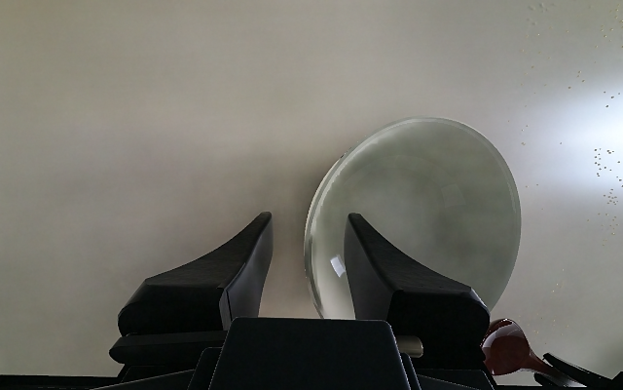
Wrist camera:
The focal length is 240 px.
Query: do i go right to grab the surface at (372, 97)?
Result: Yep.
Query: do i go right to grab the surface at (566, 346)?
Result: Yep.
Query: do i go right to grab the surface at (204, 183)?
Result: Nope.
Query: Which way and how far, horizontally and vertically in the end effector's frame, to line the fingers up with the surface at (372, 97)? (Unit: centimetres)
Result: right by 4 / up by 6
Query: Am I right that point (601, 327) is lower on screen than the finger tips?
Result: Yep.
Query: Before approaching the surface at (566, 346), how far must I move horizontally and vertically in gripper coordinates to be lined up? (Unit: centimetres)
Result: right by 26 / down by 17
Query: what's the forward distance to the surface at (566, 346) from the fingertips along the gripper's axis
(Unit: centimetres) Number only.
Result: 5
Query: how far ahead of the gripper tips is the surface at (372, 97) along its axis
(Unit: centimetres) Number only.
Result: 7
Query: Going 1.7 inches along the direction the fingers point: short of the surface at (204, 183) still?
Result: Nope.
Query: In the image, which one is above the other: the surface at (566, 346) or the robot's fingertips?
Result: The robot's fingertips.
